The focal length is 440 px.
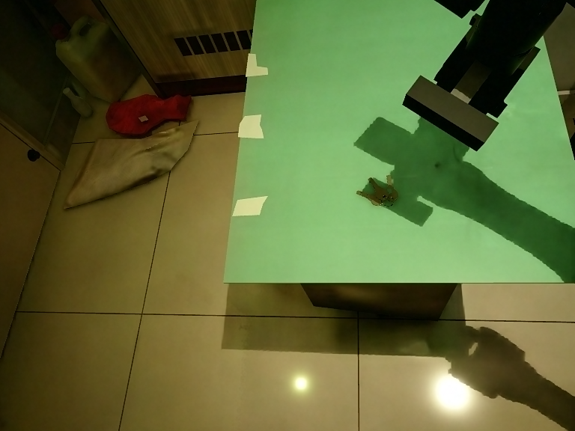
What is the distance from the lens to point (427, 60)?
72.9 cm

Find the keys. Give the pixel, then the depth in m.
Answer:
(376, 198), 0.641 m

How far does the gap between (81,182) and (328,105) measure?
1061 millimetres

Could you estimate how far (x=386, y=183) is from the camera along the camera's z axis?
65.0cm

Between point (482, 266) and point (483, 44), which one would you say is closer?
point (483, 44)

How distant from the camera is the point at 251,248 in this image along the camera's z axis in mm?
653

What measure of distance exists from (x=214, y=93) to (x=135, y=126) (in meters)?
0.290

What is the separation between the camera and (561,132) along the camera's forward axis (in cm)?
62.5

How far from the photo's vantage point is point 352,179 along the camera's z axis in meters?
0.665

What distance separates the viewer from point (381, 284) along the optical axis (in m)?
0.872

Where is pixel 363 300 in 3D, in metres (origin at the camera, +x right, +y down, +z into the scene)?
(0.175, 0.195, 1.011)

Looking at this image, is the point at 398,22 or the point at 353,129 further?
the point at 398,22

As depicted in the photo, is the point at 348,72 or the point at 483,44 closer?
the point at 483,44

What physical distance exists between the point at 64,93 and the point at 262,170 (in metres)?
1.134

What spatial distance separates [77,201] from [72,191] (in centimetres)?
5.1

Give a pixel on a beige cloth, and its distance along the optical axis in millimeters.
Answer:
(147, 154), 1442 millimeters

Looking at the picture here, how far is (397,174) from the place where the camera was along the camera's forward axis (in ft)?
2.140

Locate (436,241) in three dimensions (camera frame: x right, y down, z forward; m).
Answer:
(0.203, 0.035, 0.597)

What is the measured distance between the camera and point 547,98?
0.653 meters

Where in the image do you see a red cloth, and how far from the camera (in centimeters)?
[141, 114], 147.7 centimeters

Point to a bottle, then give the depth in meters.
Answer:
(81, 111), 1.576 meters
